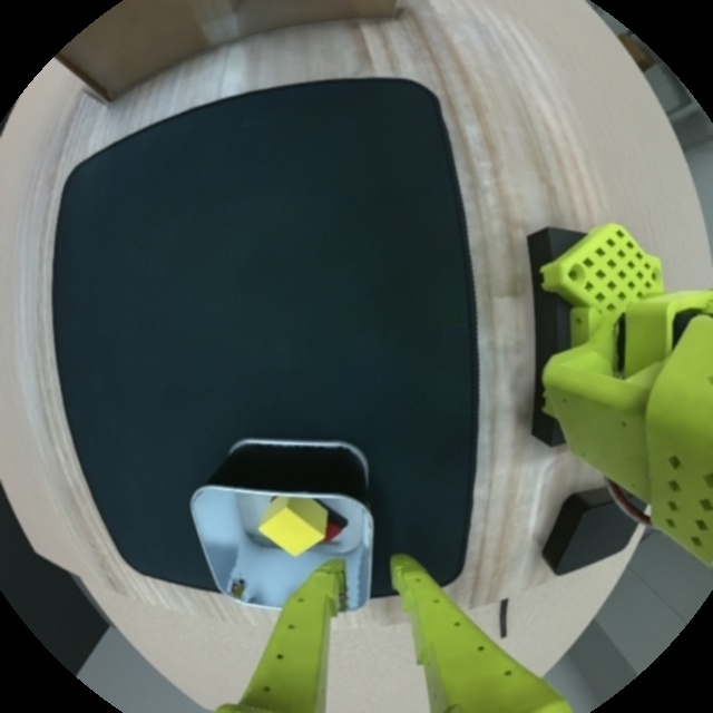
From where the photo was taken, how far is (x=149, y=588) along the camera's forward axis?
138 mm

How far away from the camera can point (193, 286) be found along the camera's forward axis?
0.371 ft

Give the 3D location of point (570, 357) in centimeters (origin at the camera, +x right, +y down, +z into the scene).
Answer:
(7.4, 0.0, 8.2)

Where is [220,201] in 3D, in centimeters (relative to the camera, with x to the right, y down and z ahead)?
(-6.1, -7.0, 10.9)

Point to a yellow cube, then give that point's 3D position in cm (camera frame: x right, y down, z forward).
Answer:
(280, 524), at (-2.9, 6.3, 9.5)

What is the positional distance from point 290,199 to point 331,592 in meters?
0.142

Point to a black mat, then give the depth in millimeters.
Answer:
(321,197), 111 millimeters

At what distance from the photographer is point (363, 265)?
4.51 inches

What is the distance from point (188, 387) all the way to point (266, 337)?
45 mm

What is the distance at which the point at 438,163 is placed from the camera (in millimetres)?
110

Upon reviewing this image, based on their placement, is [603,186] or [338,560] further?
[603,186]

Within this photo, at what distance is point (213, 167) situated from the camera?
107 millimetres

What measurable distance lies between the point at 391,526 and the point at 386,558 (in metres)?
0.024

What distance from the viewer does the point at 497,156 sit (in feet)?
0.370

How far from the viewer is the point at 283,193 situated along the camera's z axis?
0.110 m

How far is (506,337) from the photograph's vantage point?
0.123 m

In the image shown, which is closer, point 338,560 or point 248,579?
point 338,560

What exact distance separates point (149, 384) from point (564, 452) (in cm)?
22.2

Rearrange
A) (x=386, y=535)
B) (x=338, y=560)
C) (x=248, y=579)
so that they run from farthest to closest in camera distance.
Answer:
(x=386, y=535), (x=248, y=579), (x=338, y=560)
